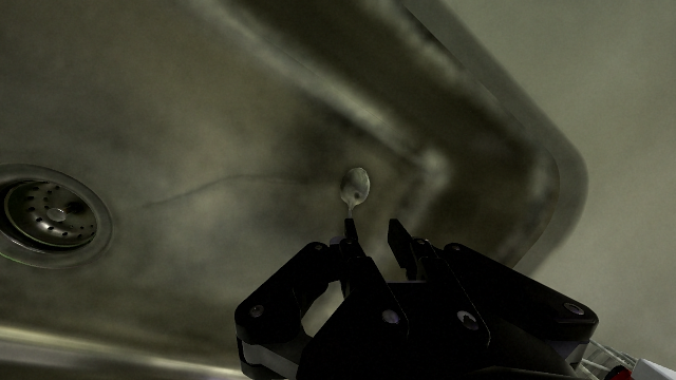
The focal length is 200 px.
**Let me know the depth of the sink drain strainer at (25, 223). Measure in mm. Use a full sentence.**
The z-distance from the camera to the sink drain strainer at (25, 223) is 220 millimeters.

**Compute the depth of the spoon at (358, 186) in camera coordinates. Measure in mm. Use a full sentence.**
The spoon at (358, 186) sits 249 millimeters from the camera.

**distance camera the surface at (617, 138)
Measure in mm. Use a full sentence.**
The depth at the surface at (617, 138) is 117 millimeters.

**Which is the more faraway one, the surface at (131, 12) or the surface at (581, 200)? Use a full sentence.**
For the surface at (131, 12) versus the surface at (581, 200), the deeper object is the surface at (131, 12).

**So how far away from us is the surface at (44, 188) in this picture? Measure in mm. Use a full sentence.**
The distance between the lens and the surface at (44, 188) is 223 millimeters.

